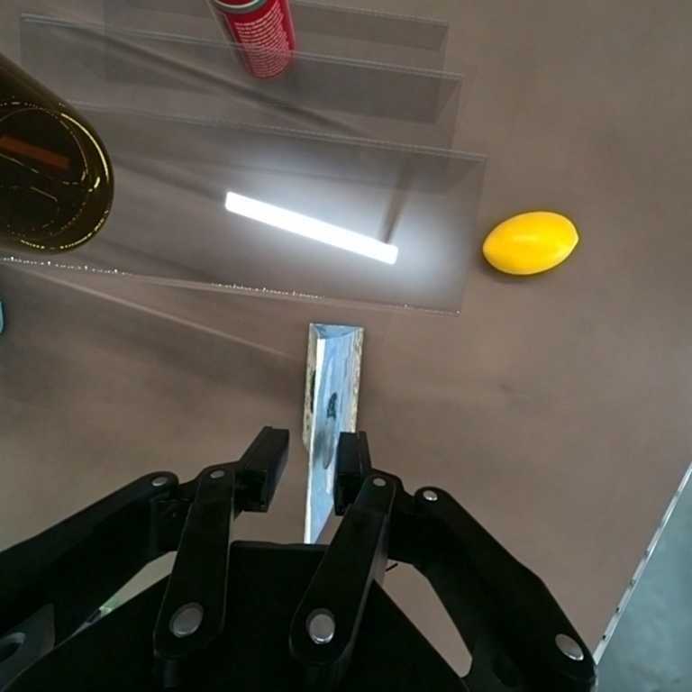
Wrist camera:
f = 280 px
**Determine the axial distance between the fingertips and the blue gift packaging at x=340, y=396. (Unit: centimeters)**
2.5 centimeters or so.

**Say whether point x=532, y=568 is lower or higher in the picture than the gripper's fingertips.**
Point x=532, y=568 is lower in the picture.

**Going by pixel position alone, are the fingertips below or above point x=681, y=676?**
In the picture, the fingertips are above point x=681, y=676.

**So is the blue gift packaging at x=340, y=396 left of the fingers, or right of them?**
From what I can see, right.

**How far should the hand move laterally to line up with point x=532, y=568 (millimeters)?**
That's 237 millimeters to the right.

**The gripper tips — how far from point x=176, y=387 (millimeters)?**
I estimate 210 millimeters.

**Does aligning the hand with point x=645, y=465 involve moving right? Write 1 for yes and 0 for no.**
1

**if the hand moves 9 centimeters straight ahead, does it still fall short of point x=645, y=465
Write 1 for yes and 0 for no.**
1

